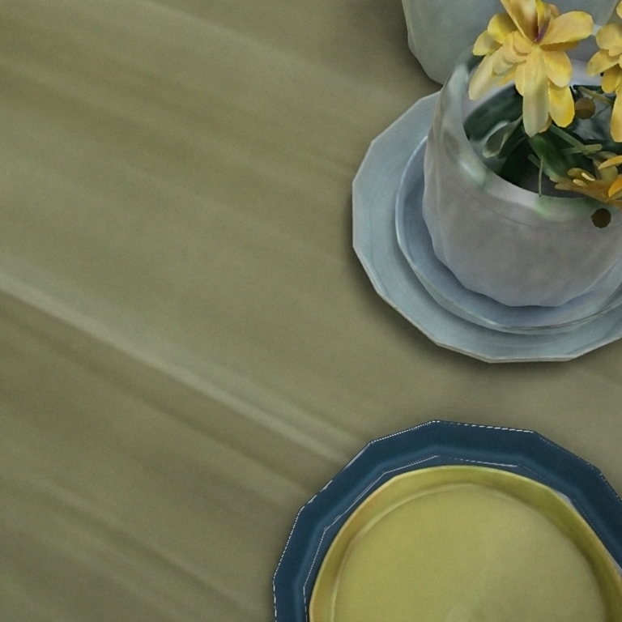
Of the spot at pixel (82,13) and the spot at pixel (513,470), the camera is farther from the spot at pixel (82,13).
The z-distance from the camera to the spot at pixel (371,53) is 39.7cm.
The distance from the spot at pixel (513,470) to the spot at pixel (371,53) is 21.8cm.
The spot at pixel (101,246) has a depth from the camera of 36.4cm.
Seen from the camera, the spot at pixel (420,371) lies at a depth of 32.7cm.
